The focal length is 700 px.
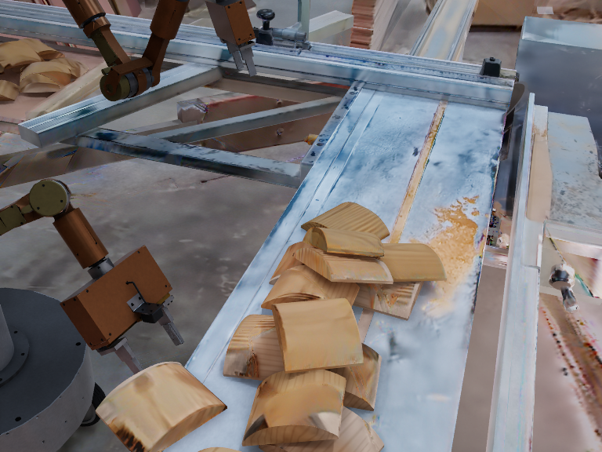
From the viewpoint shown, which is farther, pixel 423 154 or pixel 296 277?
pixel 423 154

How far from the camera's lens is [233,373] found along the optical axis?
0.942 meters

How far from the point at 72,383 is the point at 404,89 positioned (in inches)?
42.55

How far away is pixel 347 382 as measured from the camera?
0.911 metres

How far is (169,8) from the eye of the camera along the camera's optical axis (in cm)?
146.7

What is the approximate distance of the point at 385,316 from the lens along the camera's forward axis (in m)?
1.067

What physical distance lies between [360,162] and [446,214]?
9.68 inches

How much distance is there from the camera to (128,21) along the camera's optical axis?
6.561 feet

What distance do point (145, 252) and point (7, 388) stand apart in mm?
738

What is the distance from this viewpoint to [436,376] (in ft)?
3.167

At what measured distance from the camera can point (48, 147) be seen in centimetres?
231.0

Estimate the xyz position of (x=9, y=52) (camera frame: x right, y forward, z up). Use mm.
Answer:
(-766, 1827, 455)

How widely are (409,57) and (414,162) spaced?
448 mm

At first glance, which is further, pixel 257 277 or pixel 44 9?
pixel 44 9

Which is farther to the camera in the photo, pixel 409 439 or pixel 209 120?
pixel 209 120

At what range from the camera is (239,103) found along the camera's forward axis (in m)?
2.595

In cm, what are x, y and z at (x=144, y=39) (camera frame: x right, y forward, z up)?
(-43.6, 194.2, 51.9)
